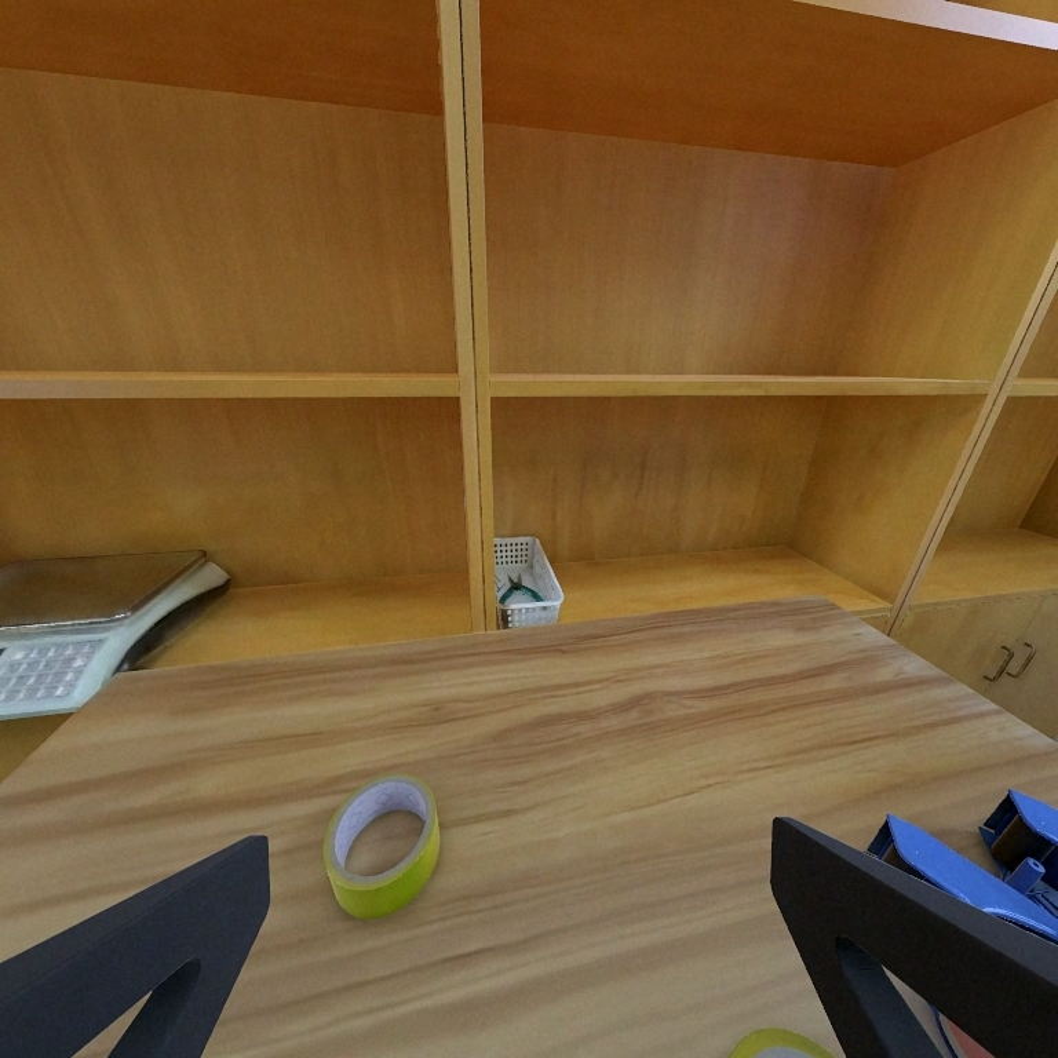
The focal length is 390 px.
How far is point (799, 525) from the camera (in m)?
1.04
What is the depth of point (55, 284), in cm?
61.9
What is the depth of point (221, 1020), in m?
0.27
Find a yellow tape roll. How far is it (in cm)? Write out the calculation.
Position in the image: (412, 868)
Edges: (324, 845), (439, 845)
Size in the image = 439 − 324 = 115 px
Actual size ≈ 9.7 cm
Depth = focal length × actual size / size in the image = 390 × 9.7 / 115 = 32.9 cm
